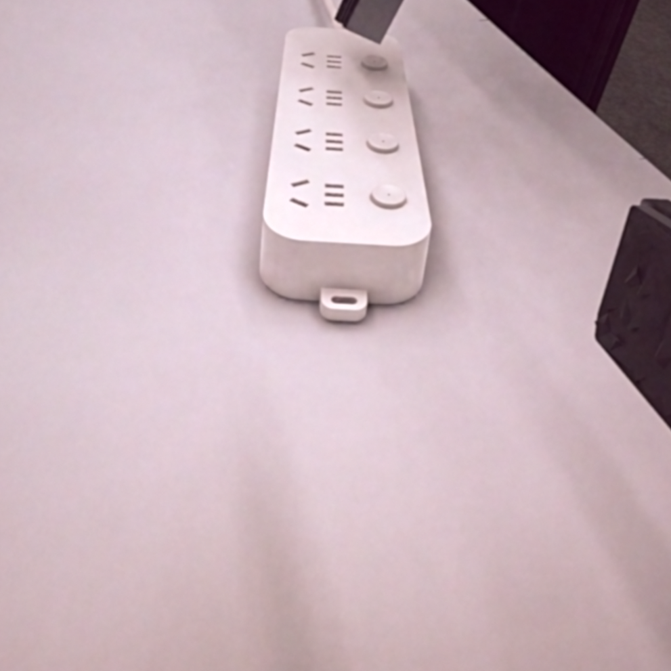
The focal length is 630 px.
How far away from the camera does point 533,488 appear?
20.5cm

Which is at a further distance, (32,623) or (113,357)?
(113,357)

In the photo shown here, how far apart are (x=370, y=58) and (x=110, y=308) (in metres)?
0.203

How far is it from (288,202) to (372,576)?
144 mm

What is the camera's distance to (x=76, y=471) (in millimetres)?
198

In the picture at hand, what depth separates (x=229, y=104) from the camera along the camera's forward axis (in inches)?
14.36

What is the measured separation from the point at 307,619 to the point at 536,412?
109mm

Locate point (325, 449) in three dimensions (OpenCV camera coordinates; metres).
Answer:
(-0.003, 0.038, 0.210)

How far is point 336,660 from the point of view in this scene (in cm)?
16.6

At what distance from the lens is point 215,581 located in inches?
6.99

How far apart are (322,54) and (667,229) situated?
305 millimetres

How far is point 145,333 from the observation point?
239mm

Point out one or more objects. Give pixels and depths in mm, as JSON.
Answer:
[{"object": "white power strip", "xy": [337, 200], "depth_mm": 254}]

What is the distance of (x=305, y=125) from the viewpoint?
29.3cm

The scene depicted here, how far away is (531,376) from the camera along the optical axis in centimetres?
23.9

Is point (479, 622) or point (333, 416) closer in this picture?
point (479, 622)

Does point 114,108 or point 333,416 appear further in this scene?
point 114,108

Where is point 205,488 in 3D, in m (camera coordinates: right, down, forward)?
(-0.041, 0.048, 0.197)
